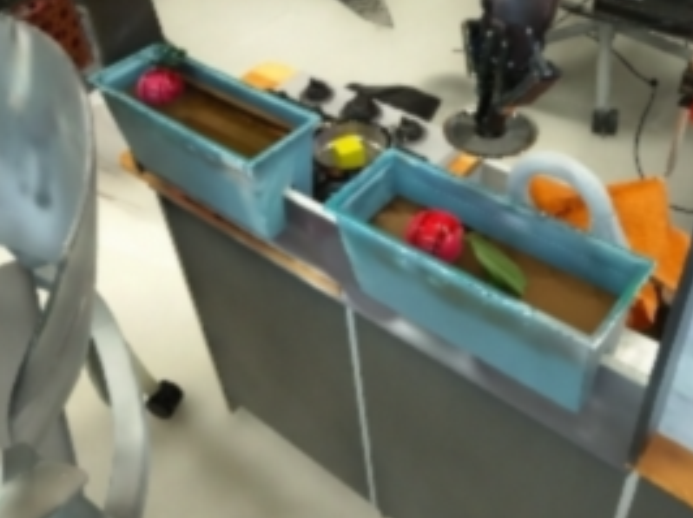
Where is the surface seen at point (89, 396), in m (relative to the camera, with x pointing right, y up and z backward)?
(-0.473, -0.251, -1.480)

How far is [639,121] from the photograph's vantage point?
189.7 cm

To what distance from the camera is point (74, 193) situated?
0.871m

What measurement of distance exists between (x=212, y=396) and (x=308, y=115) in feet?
2.652

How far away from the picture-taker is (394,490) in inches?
44.20

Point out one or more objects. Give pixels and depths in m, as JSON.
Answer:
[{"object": "gray faucet spout", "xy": [579, 183], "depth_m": 0.607}, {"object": "teal planter", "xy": [590, 316], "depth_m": 0.616}, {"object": "steel pot lid", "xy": [459, 131], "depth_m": 0.819}, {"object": "red toy", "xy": [423, 227], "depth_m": 0.658}]

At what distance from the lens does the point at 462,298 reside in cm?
63.4

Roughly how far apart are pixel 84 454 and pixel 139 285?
38.9 centimetres

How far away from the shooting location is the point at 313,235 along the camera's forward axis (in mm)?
809

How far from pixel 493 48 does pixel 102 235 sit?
49.36 inches

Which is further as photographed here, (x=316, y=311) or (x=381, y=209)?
(x=316, y=311)

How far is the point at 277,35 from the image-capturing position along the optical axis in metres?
2.344

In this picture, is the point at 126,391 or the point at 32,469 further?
the point at 126,391

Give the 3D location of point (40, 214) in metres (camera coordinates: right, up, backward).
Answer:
(-0.367, 0.055, -0.944)

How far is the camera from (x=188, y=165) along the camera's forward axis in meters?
0.833

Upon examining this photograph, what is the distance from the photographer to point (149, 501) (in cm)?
132.6

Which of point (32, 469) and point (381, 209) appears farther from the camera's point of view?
point (381, 209)

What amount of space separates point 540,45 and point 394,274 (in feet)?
0.848
